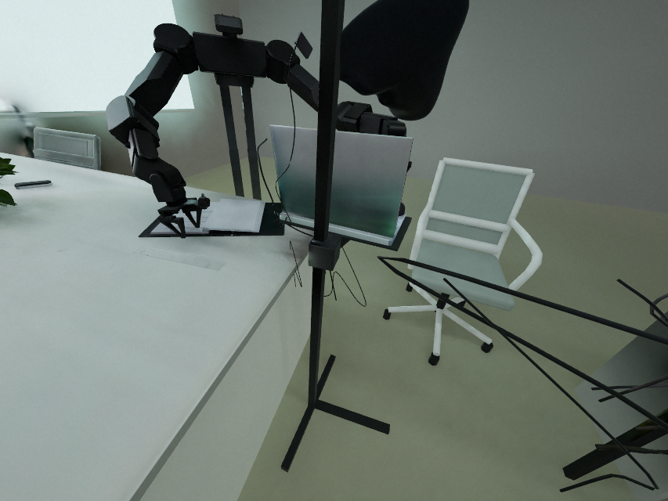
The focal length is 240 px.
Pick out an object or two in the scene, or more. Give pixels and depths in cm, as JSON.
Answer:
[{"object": "clear ruler", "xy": [154, 250], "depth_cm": 75.2}, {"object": "chair", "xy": [474, 198], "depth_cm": 137.8}]

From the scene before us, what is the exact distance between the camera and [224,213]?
0.967m

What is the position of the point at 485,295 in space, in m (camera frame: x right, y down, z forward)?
(0.714, 0.206, 1.115)

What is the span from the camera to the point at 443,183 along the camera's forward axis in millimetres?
1408

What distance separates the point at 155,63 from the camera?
0.819 meters

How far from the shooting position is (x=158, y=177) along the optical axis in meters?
0.646

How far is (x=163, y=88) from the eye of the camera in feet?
2.727

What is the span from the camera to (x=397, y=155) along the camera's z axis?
0.509 metres

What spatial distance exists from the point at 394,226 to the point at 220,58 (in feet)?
3.192

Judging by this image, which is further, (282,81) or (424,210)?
(424,210)

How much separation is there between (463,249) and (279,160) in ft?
4.174

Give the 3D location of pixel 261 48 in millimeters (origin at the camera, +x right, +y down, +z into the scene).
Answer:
(-288, -823, 953)

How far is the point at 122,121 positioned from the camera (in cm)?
67.7

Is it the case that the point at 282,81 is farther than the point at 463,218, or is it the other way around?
the point at 463,218

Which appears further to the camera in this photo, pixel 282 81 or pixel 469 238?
pixel 469 238

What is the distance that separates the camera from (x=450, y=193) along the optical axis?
4.630ft

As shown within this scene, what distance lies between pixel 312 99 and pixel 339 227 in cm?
69.2

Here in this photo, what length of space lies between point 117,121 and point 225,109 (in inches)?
21.34
